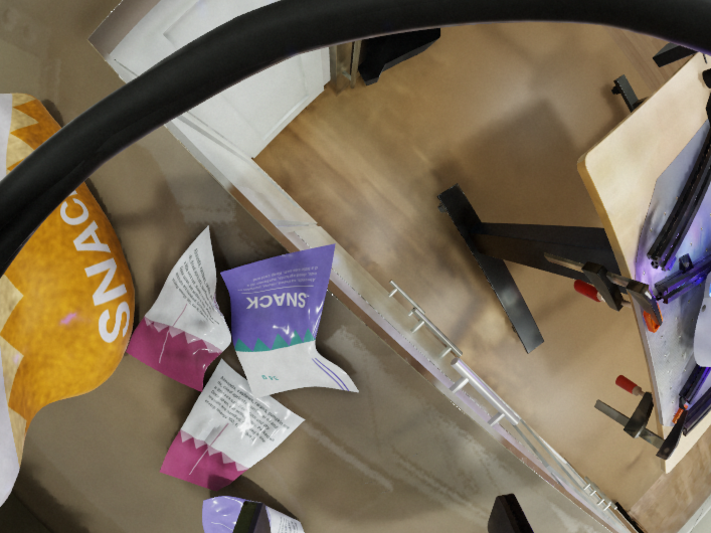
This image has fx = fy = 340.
Measure how much further back the spot at pixel <587, 426> is relative to the spot at pixel <490, 84>.
a) 9.8 cm
b) 20.6 cm
Answer:
b
Measure how much further back the spot at pixel <174, 235> is relative to the spot at pixel <220, 85>.
a) 18.8 cm
b) 4.8 cm
c) 9.5 cm
Answer:
a
Measure how much further back the spot at pixel <571, 154> is relative to the spot at pixel <229, 85>.
a) 26.0 cm
b) 53.2 cm
c) 108.9 cm
Answer:
c
Where along the depth axis is the spot at pixel <86, 161>, counting from the camera?
Answer:
3.3 cm
I want to know how far the spot at pixel <220, 85> is from the spot at pixel <490, 84>.
a) 133.6 cm
b) 32.7 cm
c) 66.1 cm
Answer:
a
